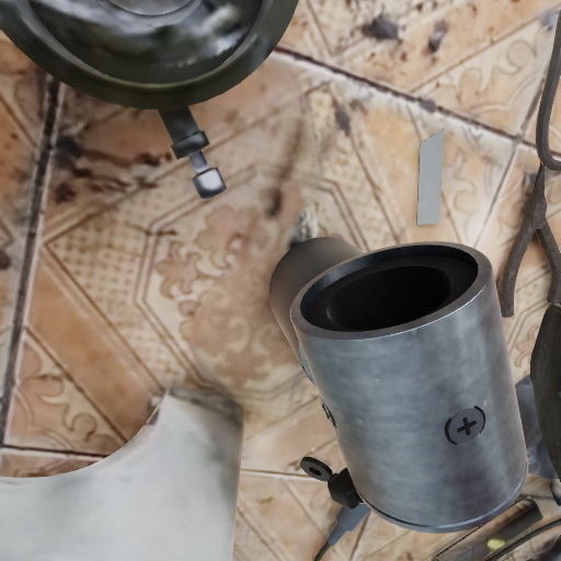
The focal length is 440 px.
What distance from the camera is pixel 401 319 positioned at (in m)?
0.225

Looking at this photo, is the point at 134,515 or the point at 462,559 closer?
the point at 134,515

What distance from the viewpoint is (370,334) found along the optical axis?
156 millimetres

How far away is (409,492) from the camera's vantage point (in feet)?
0.596

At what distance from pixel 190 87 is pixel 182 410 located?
0.206 m

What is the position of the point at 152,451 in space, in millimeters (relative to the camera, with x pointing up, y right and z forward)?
(-100, -75, 260)

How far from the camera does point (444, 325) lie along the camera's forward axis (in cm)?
15.1

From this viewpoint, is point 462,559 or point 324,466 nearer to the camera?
point 324,466

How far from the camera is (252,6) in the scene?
0.677 ft

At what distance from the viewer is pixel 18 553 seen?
18.6 cm

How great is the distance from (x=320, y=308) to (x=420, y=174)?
0.160 metres

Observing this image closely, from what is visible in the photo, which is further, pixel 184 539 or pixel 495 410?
pixel 184 539

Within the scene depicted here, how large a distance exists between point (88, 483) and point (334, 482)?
128 mm

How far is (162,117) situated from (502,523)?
1.520 feet

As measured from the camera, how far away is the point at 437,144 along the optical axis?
1.006 feet

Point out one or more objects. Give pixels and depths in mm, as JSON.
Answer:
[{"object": "grey blade", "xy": [432, 159], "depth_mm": 309}, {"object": "dark grey cord", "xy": [539, 136], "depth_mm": 282}, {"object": "grey motor housing", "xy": [416, 414], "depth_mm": 163}]

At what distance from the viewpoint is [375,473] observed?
0.615 feet

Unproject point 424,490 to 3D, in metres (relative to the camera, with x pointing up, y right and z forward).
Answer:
(-0.084, 0.058, 0.178)
